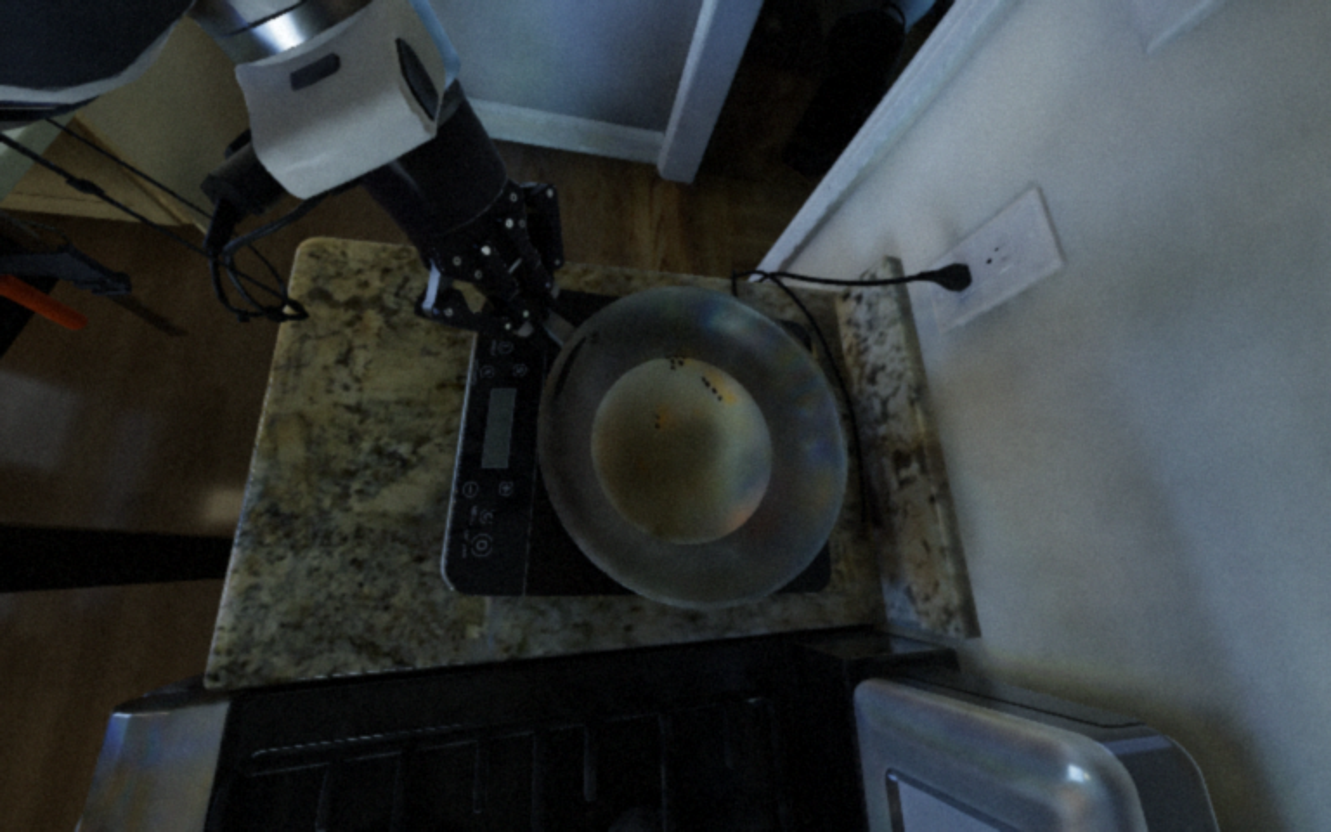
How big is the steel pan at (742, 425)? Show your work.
Actual size ≈ 26.7 cm
Opposite edges: (681, 286), (681, 606)
Size in the image = 606 − 286 = 320 px
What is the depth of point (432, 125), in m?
0.185
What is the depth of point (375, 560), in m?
0.410
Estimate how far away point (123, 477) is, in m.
1.103
